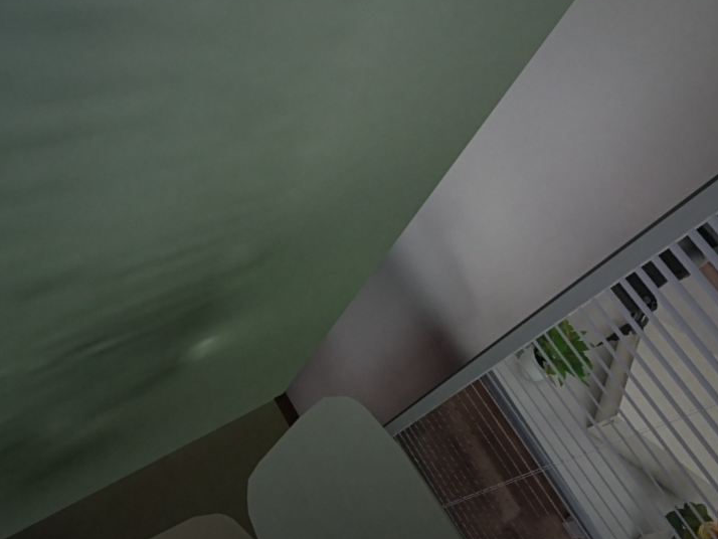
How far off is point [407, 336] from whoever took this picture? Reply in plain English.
About 105.1 cm from the camera.

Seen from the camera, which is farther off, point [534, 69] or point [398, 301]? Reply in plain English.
Point [398, 301], I'd say.

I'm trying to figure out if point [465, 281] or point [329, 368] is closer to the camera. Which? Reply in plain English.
It's point [465, 281].

